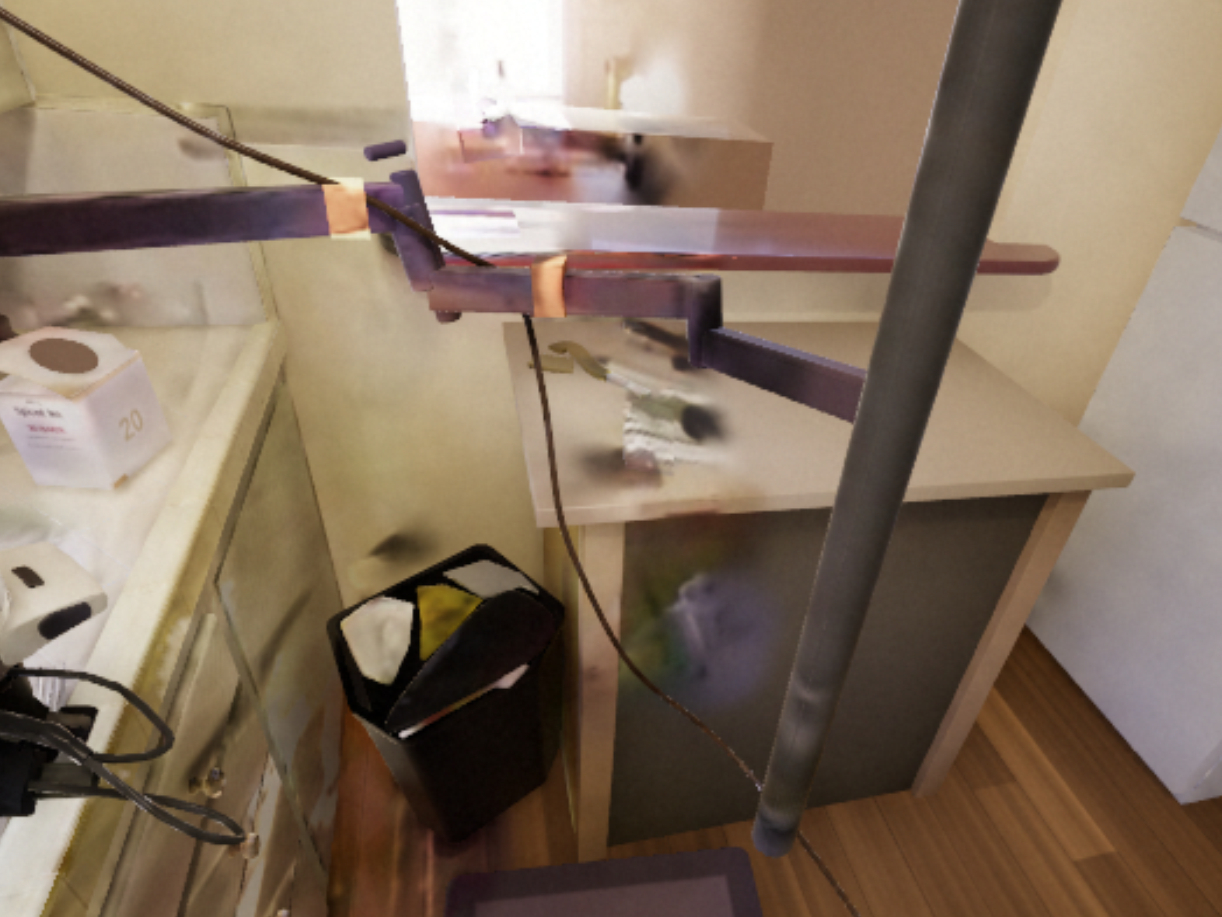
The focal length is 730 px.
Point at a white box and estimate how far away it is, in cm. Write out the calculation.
Position in the image: (89, 407)
Edge pixels: (18, 454), (104, 333)
Apparent size = sqrt((104 - 18)**2 + (454 - 333)**2) = 148 px
Actual size ~ 17.3 cm
Distance from the camera = focal length * actual size / apparent size = 730 * 17.3 / 148 = 85.3 cm
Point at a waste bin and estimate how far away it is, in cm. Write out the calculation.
Position in the image: (493, 733)
Edge pixels: (375, 741), (561, 627)
Apparent size = sqrt((561 - 375)**2 + (741 - 627)**2) = 218 px
Actual size ~ 35.2 cm
Distance from the camera = focal length * actual size / apparent size = 730 * 35.2 / 218 = 117.9 cm
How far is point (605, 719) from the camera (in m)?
1.254
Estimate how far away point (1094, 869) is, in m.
1.613
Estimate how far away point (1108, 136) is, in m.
1.508
